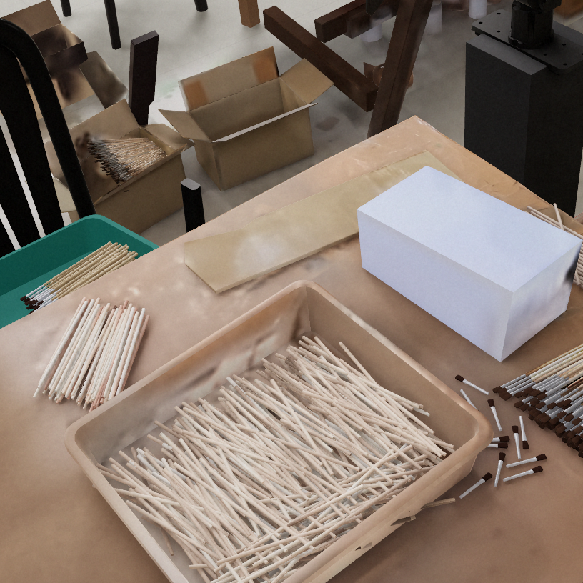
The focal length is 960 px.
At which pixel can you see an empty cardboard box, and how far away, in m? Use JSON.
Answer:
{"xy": [268, 114], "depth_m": 2.689}

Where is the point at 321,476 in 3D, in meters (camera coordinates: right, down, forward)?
(0.030, 0.183, 0.948)

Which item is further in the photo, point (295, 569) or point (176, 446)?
point (176, 446)

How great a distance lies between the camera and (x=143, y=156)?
95.97 inches

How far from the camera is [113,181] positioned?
256.0cm

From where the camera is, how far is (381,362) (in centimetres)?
101.2

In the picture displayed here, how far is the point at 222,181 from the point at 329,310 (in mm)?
1535

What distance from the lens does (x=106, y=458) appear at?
1007mm

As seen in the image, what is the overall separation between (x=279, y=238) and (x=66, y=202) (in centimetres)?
122.0

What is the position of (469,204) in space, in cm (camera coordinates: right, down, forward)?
(20.3, -9.9, 109.7)

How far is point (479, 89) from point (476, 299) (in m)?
0.635

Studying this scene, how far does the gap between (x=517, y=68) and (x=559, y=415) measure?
68.3 cm

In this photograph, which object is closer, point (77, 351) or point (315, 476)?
point (315, 476)

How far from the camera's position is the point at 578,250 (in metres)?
1.032

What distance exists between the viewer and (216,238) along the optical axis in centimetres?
124.4

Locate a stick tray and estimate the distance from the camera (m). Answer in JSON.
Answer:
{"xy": [348, 439], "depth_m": 0.977}

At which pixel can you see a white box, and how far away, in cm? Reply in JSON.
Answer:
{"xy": [490, 246], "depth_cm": 103.9}

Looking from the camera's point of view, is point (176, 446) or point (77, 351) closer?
point (176, 446)

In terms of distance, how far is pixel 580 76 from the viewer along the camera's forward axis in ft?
4.992

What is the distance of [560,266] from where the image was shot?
3.359 ft
